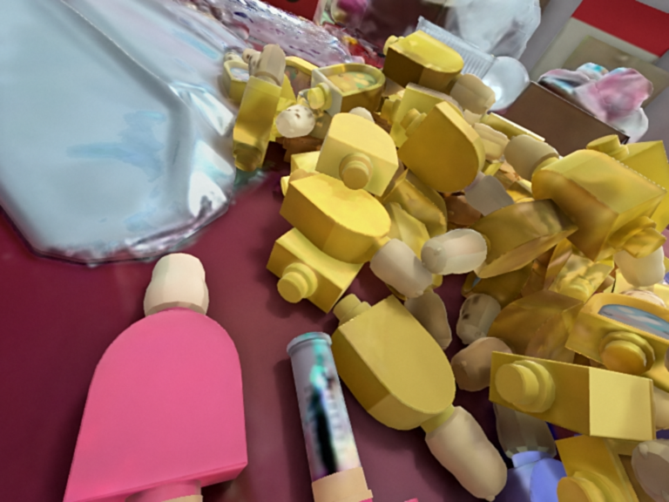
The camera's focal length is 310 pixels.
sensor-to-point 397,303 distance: 0.188 m
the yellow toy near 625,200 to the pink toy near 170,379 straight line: 0.231 m
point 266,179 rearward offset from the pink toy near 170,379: 0.158 m
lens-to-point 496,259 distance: 0.183 m
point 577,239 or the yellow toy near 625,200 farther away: point 577,239
